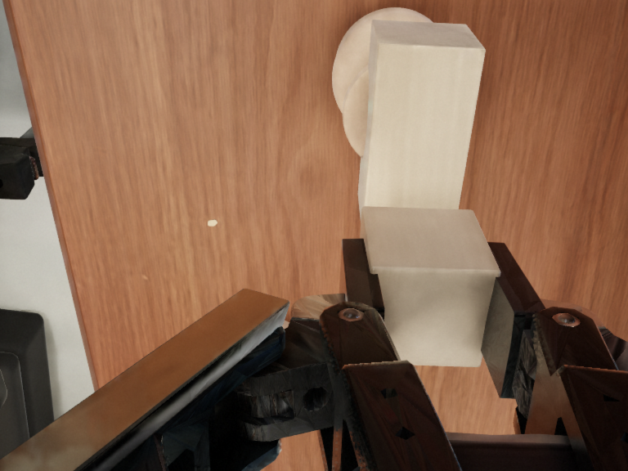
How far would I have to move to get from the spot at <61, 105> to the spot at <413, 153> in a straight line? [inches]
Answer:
Measured point to point, the spot at <61, 105> and the spot at <413, 153> are 6.5 inches apart.
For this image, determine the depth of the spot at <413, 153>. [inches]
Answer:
The spot at <413, 153> sits 7.8 inches from the camera.
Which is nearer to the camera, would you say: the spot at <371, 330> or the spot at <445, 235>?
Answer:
Comparing the spot at <371, 330> and the spot at <445, 235>, the smaller distance from the camera belongs to the spot at <371, 330>.
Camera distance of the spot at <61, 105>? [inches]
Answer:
The distance between the lens and the spot at <61, 105> is 11.2 inches.
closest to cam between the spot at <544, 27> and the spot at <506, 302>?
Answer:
In the comparison between the spot at <544, 27> and the spot at <506, 302>, the closer to the camera is the spot at <506, 302>.
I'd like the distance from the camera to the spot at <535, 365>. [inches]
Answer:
Looking through the camera, the spot at <535, 365> is about 5.0 inches away.
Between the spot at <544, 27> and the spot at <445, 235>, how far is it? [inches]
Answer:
Going straight from the spot at <445, 235> to the spot at <544, 27> covers 5.6 inches.
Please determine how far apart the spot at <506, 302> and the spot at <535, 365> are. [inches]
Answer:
The spot at <506, 302> and the spot at <535, 365> sit about 0.6 inches from each other.
